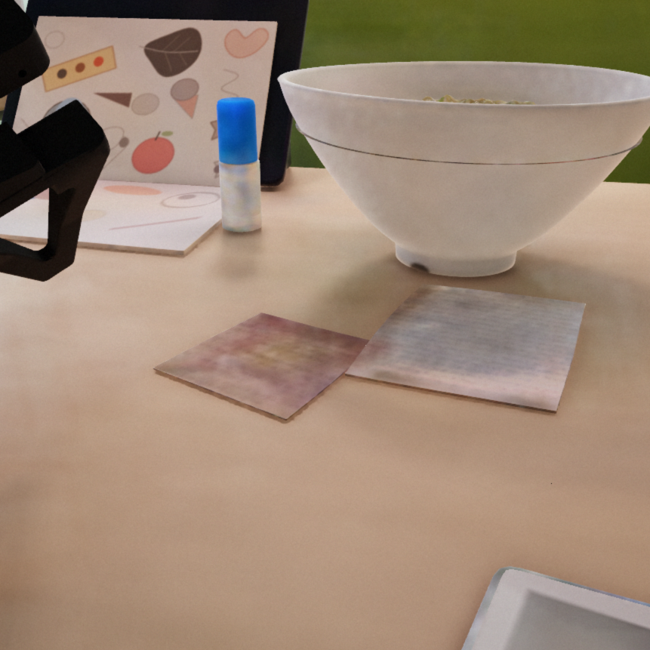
**Question:** Measure how far the small white bottle at (245, 206) and the small grey-white paper slip at (431, 339) are from each other. Measure in m.
**Answer:** About 0.197 m

**Question:** Measure how far the point at (519, 331) and the pinkish brown paper slip at (248, 364) are from each other. Measure in m.
**Answer:** About 0.129 m

**Question:** Measure how far the black tablet at (275, 154) and the white bowl at (485, 187) are from each other. Measure in m.
**Answer:** About 0.285 m

**Question:** Measure how far the point at (115, 135) and the point at (427, 212) are from each other. Measure in m.
**Answer:** About 0.350 m

**Question:** Measure how far the point at (501, 349) and the point at (353, 47) are from each other. Measure in m.
**Answer:** About 0.941 m

